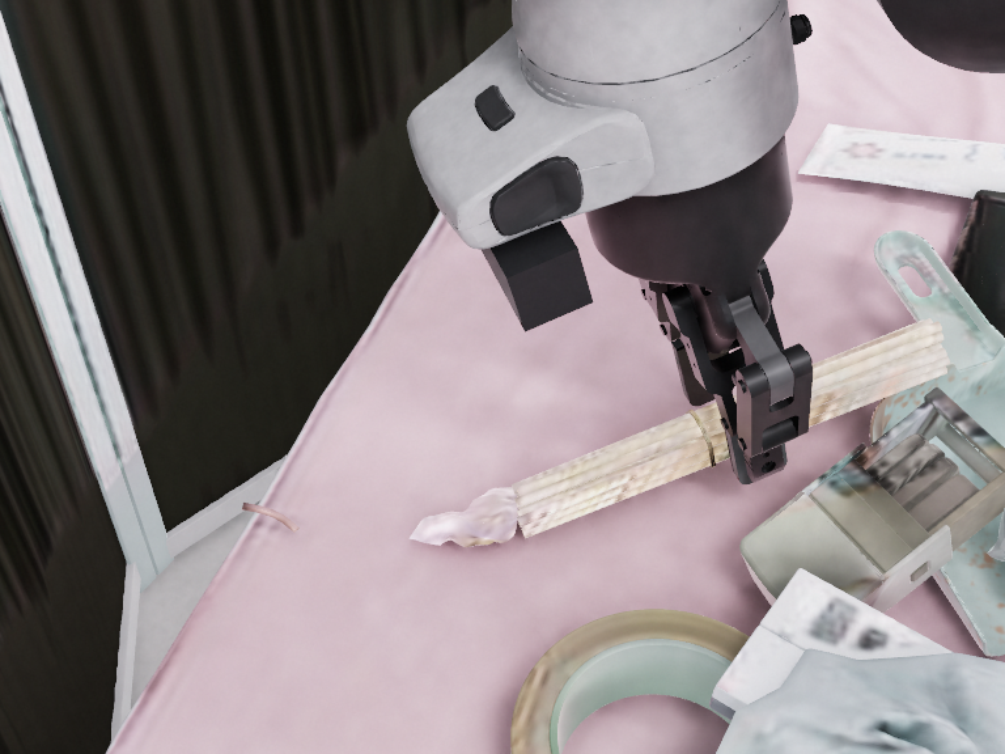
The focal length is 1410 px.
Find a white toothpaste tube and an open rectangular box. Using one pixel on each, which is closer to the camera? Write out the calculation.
White toothpaste tube: at (967, 161), depth ≈ 74.6 cm
Open rectangular box: at (907, 509), depth ≈ 55.6 cm
Compare the depths: 55.6 < 74.6
Closer: open rectangular box
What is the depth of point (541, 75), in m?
0.45
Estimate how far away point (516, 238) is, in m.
0.47
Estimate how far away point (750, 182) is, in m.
0.47
